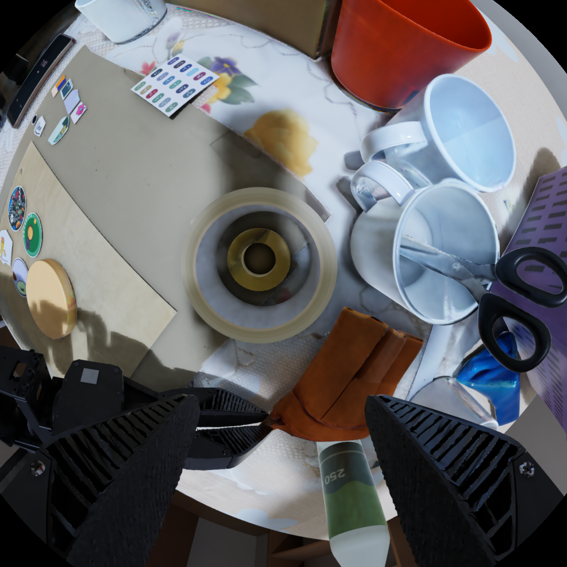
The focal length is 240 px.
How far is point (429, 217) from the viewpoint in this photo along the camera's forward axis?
16.6 centimetres

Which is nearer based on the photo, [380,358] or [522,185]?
[380,358]

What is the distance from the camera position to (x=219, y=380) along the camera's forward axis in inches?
8.52

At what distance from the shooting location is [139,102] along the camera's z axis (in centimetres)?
15.6

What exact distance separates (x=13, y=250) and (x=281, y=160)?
0.37 m

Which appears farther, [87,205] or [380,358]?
[87,205]

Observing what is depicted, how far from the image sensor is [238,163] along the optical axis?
17.2 centimetres

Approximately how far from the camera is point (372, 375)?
15.2cm

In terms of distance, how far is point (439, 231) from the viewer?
16.3 cm

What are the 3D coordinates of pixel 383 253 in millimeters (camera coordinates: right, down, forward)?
(52, -16, 120)

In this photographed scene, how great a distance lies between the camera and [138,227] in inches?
7.19

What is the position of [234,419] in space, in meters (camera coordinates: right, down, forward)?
(-0.042, 0.117, 0.185)

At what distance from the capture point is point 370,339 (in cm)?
14.9

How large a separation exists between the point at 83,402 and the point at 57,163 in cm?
25.1

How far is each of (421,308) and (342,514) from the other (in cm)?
16.8

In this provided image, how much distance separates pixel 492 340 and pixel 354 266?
0.396 ft

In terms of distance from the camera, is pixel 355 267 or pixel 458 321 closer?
pixel 458 321

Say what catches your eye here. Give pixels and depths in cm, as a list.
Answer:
- small label sticker sheet (182, 71): 14.9 cm
- thick light orange disc (48, 289): 17.5 cm
- light tan board (125, 308): 19.6 cm
